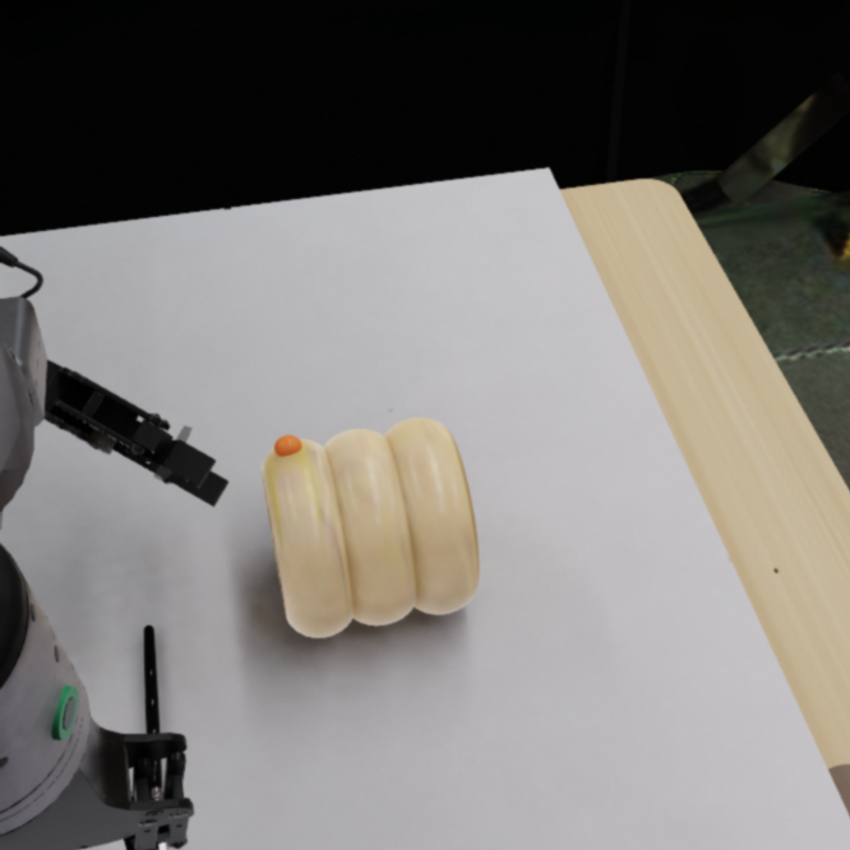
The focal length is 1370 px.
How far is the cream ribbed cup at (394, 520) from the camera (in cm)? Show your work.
Real size ≈ 10.0 cm
Edge pixels: (273, 541), (473, 508)
Size in the image = √((473 - 273)² + (541 - 508)²) = 203 px
Depth = focal length · real size / size in the image = 1370 · 10.0 / 203 = 67.5 cm
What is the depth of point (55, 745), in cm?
34.1
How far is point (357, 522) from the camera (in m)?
0.669
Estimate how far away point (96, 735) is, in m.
0.423
